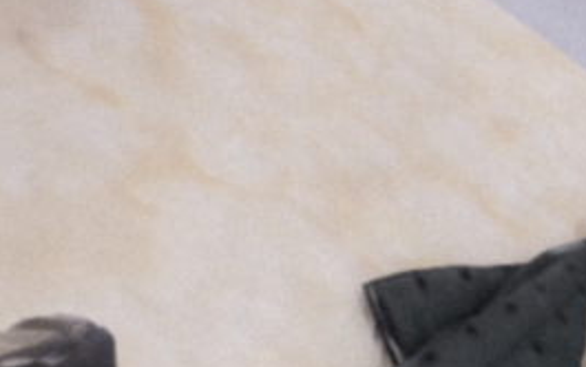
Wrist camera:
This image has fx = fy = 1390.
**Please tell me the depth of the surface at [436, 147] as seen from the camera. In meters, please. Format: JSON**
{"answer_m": 0.521}

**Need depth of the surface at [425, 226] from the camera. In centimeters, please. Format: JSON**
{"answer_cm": 48.7}

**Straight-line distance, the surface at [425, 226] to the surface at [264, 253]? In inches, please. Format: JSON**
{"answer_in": 3.0}

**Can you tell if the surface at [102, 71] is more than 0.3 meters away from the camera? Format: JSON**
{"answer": true}

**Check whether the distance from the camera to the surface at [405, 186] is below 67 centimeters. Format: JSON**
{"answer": true}

